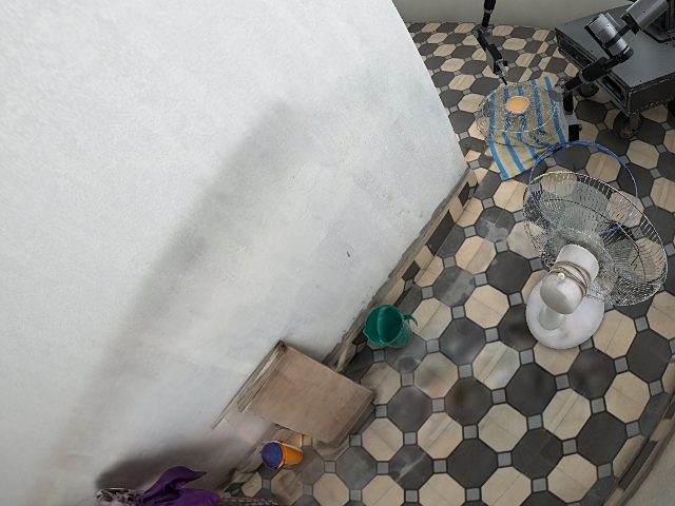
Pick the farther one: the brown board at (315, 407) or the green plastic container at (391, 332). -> green plastic container
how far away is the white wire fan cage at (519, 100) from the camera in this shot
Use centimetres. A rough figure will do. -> 131
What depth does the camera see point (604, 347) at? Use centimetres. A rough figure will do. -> 81
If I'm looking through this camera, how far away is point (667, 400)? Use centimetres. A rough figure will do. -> 61
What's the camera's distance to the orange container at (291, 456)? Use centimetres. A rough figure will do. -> 112
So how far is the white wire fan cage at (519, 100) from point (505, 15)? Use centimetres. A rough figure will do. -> 92
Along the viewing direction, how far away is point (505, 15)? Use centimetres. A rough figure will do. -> 163
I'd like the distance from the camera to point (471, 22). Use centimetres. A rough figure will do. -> 188
